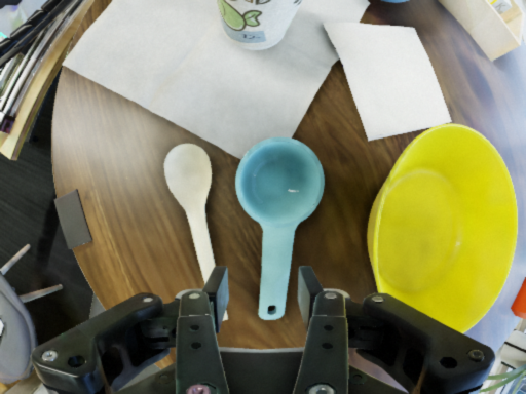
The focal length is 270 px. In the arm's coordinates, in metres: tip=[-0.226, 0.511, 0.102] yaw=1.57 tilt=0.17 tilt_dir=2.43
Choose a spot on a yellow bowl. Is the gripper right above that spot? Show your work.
Yellow bowl: pixel (443, 225)
Where the gripper would land: (253, 258)
Gap right in the picture ≈ 0.192 m
Gap up in the picture ≈ 0.021 m
Picture right, in the arm's axes = (cos(yaw), sin(yaw)) = (cos(1.57), sin(1.57)) = (0.001, 1.000)
Picture up, in the arm's axes = (-sin(yaw), cos(yaw)) = (-1.000, 0.001)
Move = gap right * picture right + gap up * picture up = 0.192 * (0.001, 1.000) + 0.021 * (-1.000, 0.001) = (-0.021, 0.192) m
Target = tip + move = (-0.226, 0.511) + (-0.021, 0.192) = (-0.247, 0.703) m
Distance to move = sqrt((-0.021)^2 + 0.192^2) = 0.193 m
Lined up (within 0.02 m)? 0.193 >= 0.02, so no
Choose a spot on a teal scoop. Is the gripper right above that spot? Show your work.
Teal scoop: pixel (264, 171)
Where the gripper would land: (253, 258)
Gap right in the picture ≈ 0.008 m
Gap up in the picture ≈ 0.069 m
Picture right, in the arm's axes = (cos(yaw), sin(yaw)) = (cos(1.57), sin(1.57)) = (0.001, 1.000)
Picture up, in the arm's axes = (-sin(yaw), cos(yaw)) = (-1.000, 0.001)
Move = gap right * picture right + gap up * picture up = 0.008 * (0.001, 1.000) + 0.069 * (-1.000, 0.001) = (-0.069, 0.008) m
Target = tip + move = (-0.226, 0.511) + (-0.069, 0.008) = (-0.295, 0.519) m
Distance to move = sqrt((-0.069)^2 + 0.008^2) = 0.069 m
Lined up (within 0.02 m)? 0.069 >= 0.02, so no
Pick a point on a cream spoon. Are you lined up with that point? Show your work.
Cream spoon: pixel (187, 171)
Where the gripper would land: (253, 258)
Gap right in the picture ≈ -0.053 m
Gap up in the picture ≈ 0.069 m
Picture right, in the arm's axes = (cos(yaw), sin(yaw)) = (cos(1.57), sin(1.57)) = (0.001, 1.000)
Picture up, in the arm's axes = (-sin(yaw), cos(yaw)) = (-1.000, 0.001)
Move = gap right * picture right + gap up * picture up = -0.053 * (0.001, 1.000) + 0.069 * (-1.000, 0.001) = (-0.069, -0.053) m
Target = tip + move = (-0.226, 0.511) + (-0.069, -0.053) = (-0.295, 0.458) m
Distance to move = sqrt((-0.069)^2 + (-0.053)^2) = 0.087 m
Lined up (within 0.02 m)? 0.087 >= 0.02, so no
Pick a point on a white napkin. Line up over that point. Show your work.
White napkin: pixel (385, 68)
Where the gripper would land: (253, 258)
Gap right in the picture ≈ 0.130 m
Gap up in the picture ≈ 0.178 m
Picture right, in the arm's axes = (cos(yaw), sin(yaw)) = (cos(1.57), sin(1.57)) = (0.001, 1.000)
Picture up, in the arm's axes = (-sin(yaw), cos(yaw)) = (-1.000, 0.001)
Move = gap right * picture right + gap up * picture up = 0.130 * (0.001, 1.000) + 0.178 * (-1.000, 0.001) = (-0.178, 0.130) m
Target = tip + move = (-0.226, 0.511) + (-0.178, 0.130) = (-0.404, 0.641) m
Distance to move = sqrt((-0.178)^2 + 0.130^2) = 0.220 m
Already lined up (within 0.02 m)? 0.220 >= 0.02, so no
